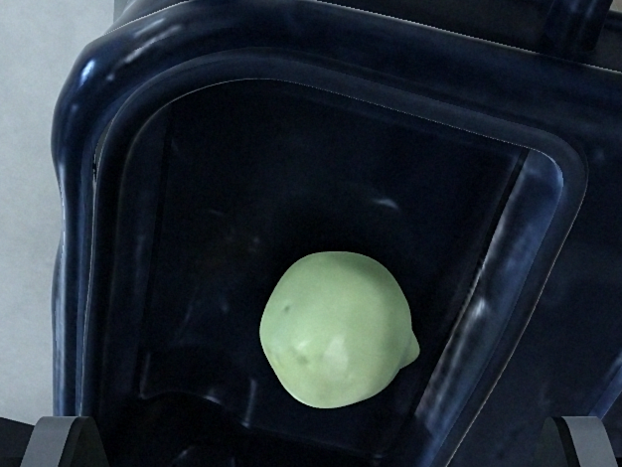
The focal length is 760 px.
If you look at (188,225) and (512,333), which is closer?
(512,333)

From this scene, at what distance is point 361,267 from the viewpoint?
17.2cm

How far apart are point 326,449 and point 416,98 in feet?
0.454

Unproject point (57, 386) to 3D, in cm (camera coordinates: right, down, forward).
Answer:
(-6.6, 4.0, 20.0)

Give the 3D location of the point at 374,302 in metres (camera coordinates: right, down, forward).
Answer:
(0.014, 0.015, 0.167)

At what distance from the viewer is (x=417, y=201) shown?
17.6cm

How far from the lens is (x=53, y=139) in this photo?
0.508 feet

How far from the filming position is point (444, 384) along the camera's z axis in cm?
19.6

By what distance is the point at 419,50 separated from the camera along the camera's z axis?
0.134m

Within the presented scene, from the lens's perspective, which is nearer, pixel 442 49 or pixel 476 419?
pixel 442 49

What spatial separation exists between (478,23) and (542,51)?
0.043ft

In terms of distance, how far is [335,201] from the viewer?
180mm

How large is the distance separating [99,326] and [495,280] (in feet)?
0.299

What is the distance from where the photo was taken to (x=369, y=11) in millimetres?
142

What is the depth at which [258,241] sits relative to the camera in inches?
7.50

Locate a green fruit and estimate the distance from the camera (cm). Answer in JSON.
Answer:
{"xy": [351, 347], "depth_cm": 16.4}

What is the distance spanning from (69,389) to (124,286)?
0.037m
